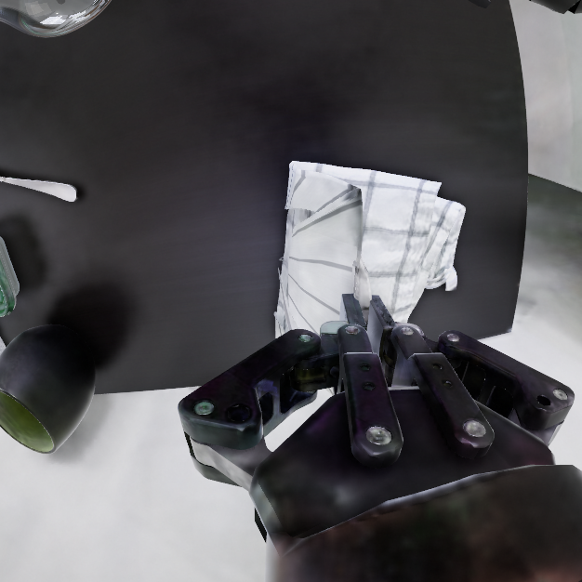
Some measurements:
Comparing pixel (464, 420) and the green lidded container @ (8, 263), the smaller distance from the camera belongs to pixel (464, 420).
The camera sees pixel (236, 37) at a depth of 0.181 m.
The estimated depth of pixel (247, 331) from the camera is 0.291 m.
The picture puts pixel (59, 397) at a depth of 0.226 m.
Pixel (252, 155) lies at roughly 0.222 m from the camera.
